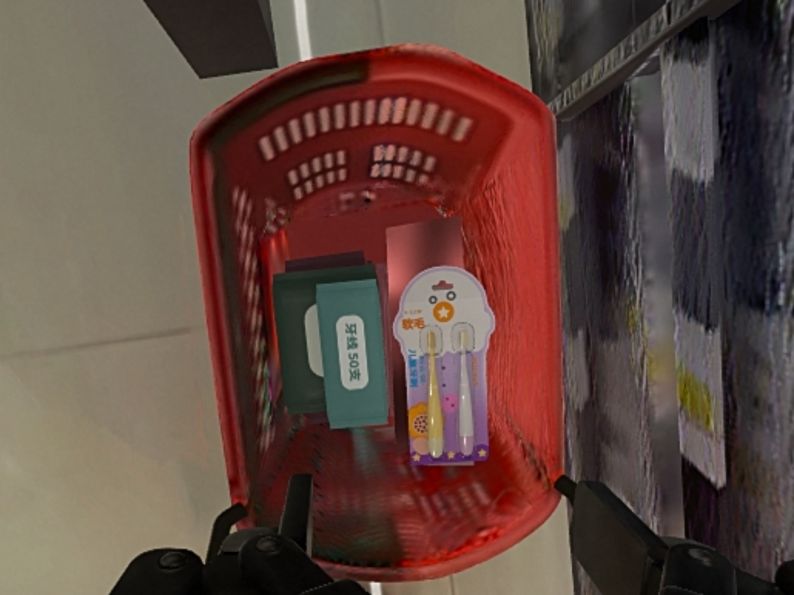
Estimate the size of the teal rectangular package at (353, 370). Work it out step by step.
Physical size ≈ 17.0 cm
Edge pixels: (345, 282), (359, 426)
Size in pixels = √((359 − 345)² + (426 − 282)²) = 145 px
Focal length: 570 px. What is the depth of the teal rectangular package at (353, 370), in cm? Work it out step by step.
Distance = focal length × physical size ÷ size in pixels = 570 × 17.0 ÷ 145 = 66.8 cm
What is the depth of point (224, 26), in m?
0.661
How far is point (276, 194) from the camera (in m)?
0.702
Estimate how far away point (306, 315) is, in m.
0.659
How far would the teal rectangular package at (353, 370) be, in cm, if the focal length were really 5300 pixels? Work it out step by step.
Distance = focal length × physical size ÷ size in pixels = 5300 × 17.0 ÷ 145 = 621.4 cm
